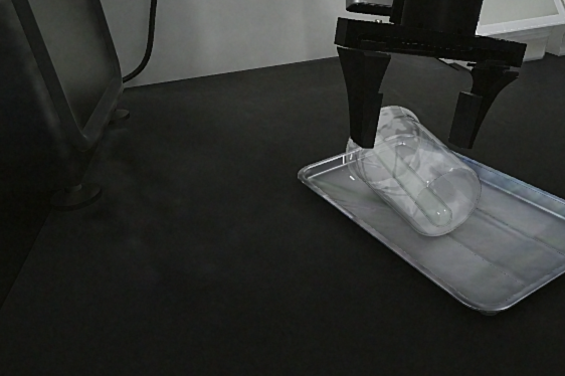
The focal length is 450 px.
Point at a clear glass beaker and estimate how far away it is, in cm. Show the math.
Location: (427, 185)
Opposite edges: (386, 201), (442, 142)
Apparent size = sqrt((442 - 386)^2 + (201 - 142)^2) = 81 px
True size ≈ 6.4 cm
Depth = focal length * true size / apparent size = 450 * 6.4 / 81 = 35.6 cm
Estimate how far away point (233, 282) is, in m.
0.337
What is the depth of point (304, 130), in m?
0.575
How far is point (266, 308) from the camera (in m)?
0.311
